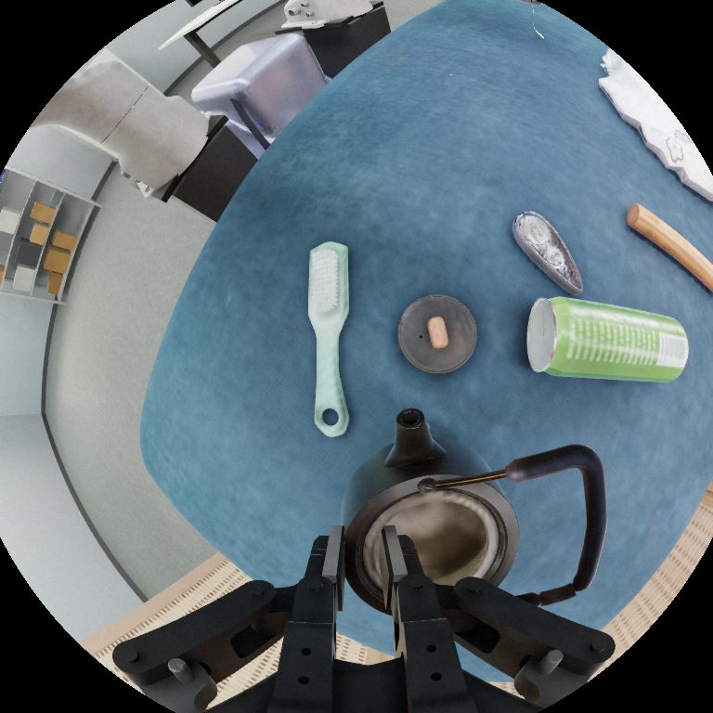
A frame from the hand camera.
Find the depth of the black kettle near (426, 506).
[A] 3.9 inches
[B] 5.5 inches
B
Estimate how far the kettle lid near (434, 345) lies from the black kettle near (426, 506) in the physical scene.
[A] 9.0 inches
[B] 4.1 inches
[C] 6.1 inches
B
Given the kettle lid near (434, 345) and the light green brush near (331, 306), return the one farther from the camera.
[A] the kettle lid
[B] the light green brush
B
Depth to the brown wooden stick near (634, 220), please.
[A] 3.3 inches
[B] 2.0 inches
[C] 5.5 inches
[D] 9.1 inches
C
